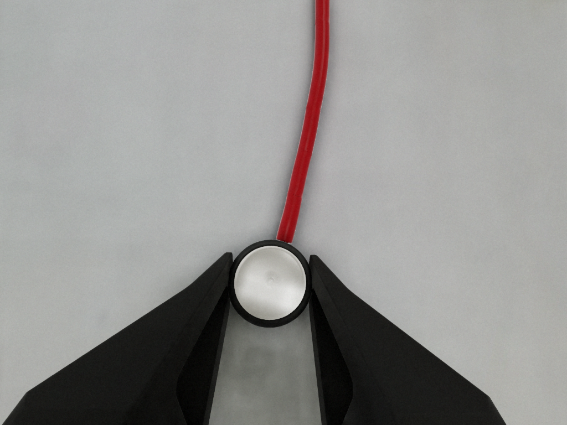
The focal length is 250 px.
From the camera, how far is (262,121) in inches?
5.47

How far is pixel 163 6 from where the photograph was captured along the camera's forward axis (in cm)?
14.3

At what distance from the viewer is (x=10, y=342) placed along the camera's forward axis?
12.5 cm

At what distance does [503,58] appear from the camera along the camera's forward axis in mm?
147

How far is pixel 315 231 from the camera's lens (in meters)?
0.13

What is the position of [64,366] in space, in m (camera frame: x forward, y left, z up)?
(0.124, 0.108, -0.076)

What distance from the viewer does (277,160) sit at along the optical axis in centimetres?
13.7

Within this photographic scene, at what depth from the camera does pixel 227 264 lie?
0.10m

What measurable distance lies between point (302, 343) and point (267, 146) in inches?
4.14

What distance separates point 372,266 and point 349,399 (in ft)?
0.21

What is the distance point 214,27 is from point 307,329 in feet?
0.57

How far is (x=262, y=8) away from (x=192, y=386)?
0.613ft

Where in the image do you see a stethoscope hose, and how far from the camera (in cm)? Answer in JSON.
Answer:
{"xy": [316, 83], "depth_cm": 13.3}

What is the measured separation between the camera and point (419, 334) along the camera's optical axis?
0.430 feet

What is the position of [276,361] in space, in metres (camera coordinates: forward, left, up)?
(0.128, 0.004, -0.075)
